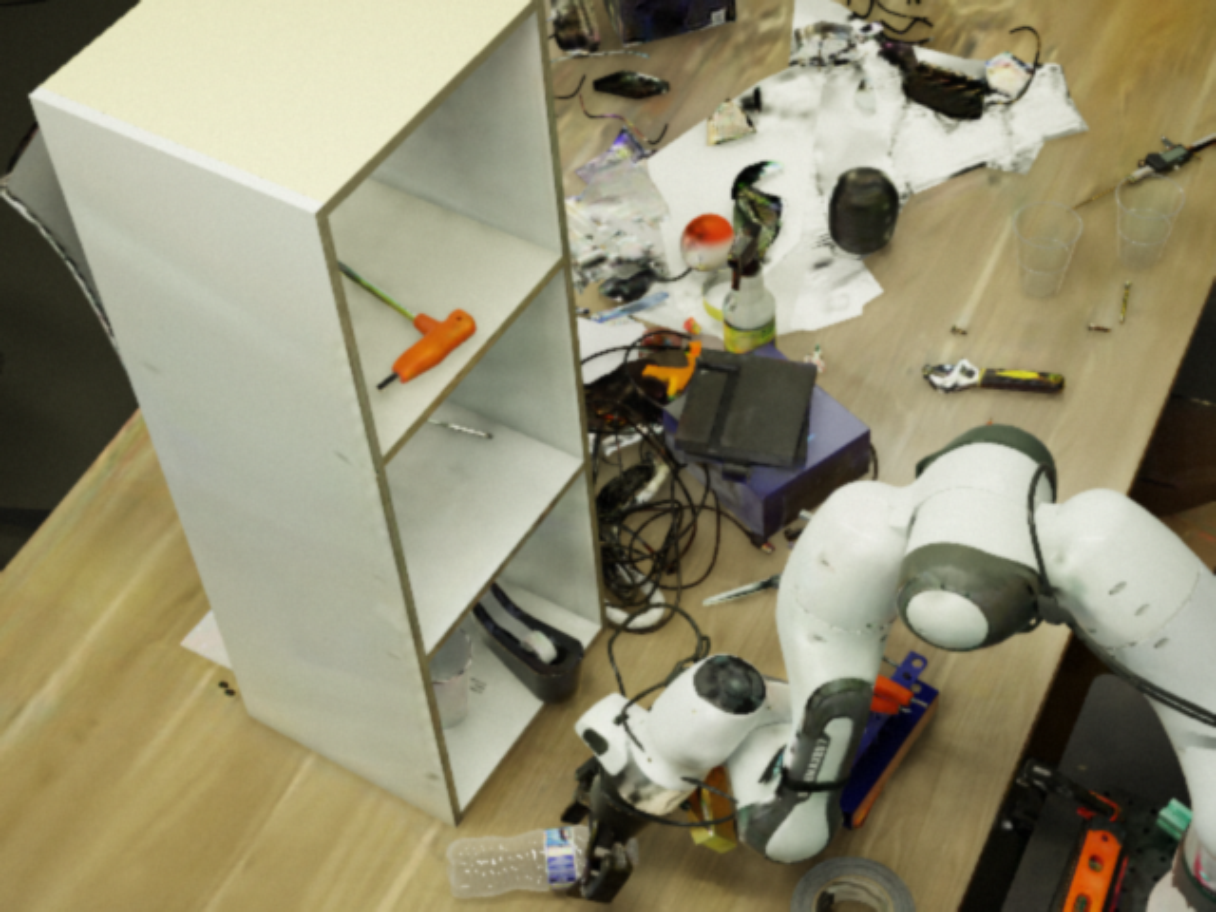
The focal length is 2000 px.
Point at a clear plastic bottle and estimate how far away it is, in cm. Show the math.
Location: (466, 869)
Opposite edges: (516, 836), (521, 888)
Span in pixels = √((521 - 516)² + (888 - 836)²) = 52 px
Physical span ≈ 5.5 cm
Distance from the camera = focal length · physical span / span in pixels = 2000 · 5.5 / 52 = 211.5 cm
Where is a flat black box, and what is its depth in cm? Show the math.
Location: (730, 394)
Opposite edges: (685, 397), (807, 416)
Span in pixels = √((807 - 685)² + (416 - 397)²) = 123 px
Physical span ≈ 14.9 cm
Distance from the camera = focal length · physical span / span in pixels = 2000 · 14.9 / 123 = 242.3 cm
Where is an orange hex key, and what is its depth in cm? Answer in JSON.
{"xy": [434, 339], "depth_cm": 178.8}
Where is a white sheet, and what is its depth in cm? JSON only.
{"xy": [810, 282], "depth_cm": 270.3}
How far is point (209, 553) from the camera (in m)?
2.046
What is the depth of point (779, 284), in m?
2.704
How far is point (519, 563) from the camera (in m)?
2.337
